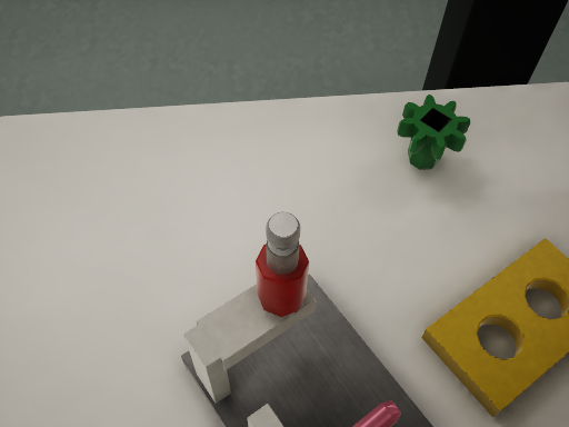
What's the as-the-crow-flies distance from the green rotor @ (423, 151) to the red octagonal cylinder @ (279, 260)? 196 millimeters
Calculate the distance from the yellow rectangular plate @ (516, 371) to the spot at pixel (450, 264). 80 millimeters
Which has the lower depth value, the spot at pixel (307, 214) or the red octagonal cylinder @ (279, 260)? the red octagonal cylinder @ (279, 260)
What is the depth value of the spot at pixel (346, 171)? 430 millimeters
